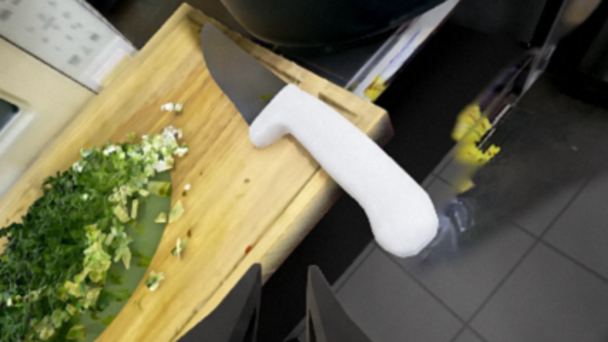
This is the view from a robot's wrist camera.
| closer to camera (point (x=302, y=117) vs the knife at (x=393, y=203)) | the knife at (x=393, y=203) |
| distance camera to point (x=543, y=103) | 37.6in |
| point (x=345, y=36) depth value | 9.1in |
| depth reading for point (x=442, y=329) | 32.6in |
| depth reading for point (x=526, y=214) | 33.7in |
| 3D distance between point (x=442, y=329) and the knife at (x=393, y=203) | 36.0in |
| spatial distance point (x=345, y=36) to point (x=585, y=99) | 44.3in |
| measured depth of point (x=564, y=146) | 34.8in |
